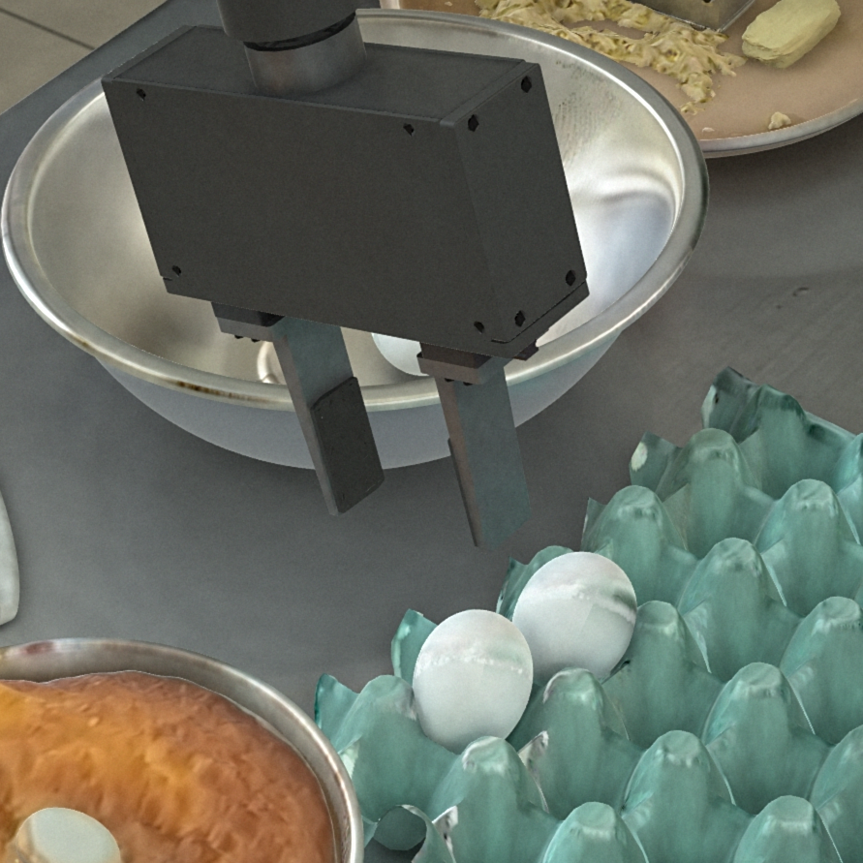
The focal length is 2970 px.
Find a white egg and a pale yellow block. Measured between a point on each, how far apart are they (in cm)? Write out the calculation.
White egg: at (451, 699), depth: about 105.9 cm
Pale yellow block: at (793, 28), depth: about 143.9 cm
Offset across the image: about 34.7 cm
Depth offset = 143.9 - 105.9 = 38.0 cm
Total distance = sqrt(offset across the image^2 + depth offset^2) = sqrt(34.7^2 + 38.0^2) = 51.5 cm
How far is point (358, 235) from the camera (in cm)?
94.9
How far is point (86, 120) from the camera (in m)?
1.27
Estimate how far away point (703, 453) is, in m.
1.17
